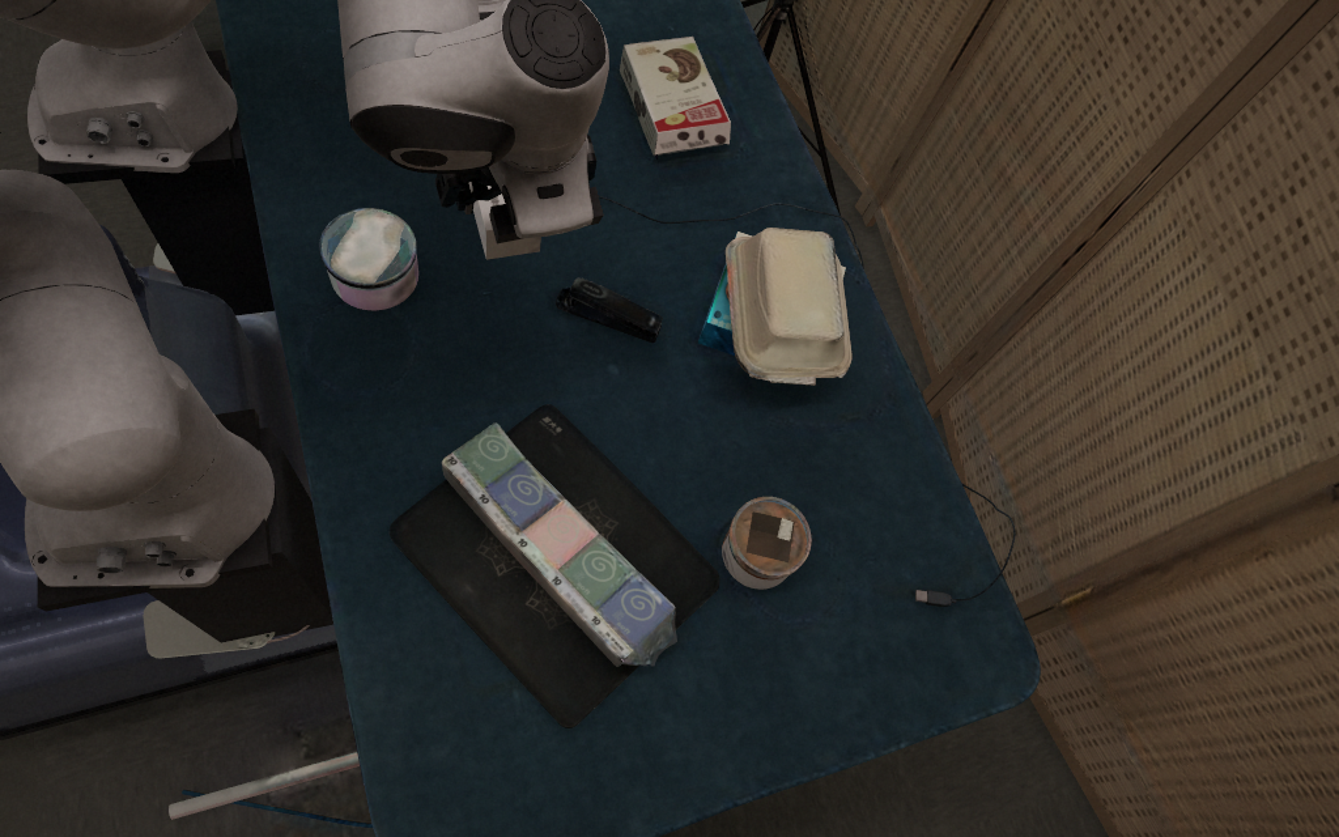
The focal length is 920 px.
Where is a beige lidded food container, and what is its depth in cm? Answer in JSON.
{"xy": [804, 301], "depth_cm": 101.4}
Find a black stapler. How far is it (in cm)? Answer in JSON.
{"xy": [624, 313], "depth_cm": 106.6}
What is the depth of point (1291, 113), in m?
1.09
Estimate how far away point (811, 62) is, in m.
2.11
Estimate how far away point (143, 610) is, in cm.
119.8
